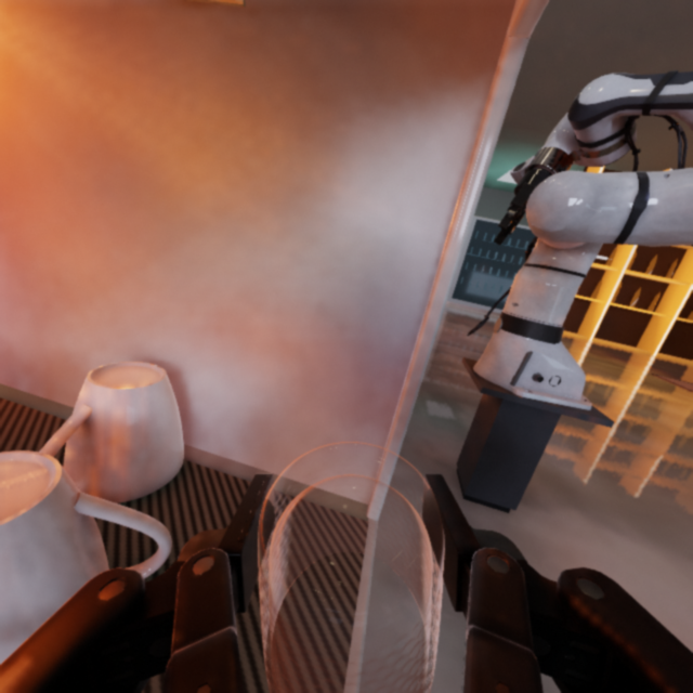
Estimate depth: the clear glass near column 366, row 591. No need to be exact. The picture puts the clear glass near column 366, row 591 at a depth of 8 cm.
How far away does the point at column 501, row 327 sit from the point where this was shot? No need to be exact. Seen from the camera, the point at column 501, row 327 lies at a depth of 62 cm.
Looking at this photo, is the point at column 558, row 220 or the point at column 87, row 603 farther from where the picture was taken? Measured from the camera, the farther of the point at column 558, row 220 and the point at column 87, row 603 is the point at column 558, row 220.
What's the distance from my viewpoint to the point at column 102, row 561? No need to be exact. By my estimate, the point at column 102, row 561 is 15 cm from the camera.
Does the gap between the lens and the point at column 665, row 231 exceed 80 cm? no
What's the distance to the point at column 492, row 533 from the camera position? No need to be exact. The camera is separated from the point at column 492, row 533 by 9 cm.
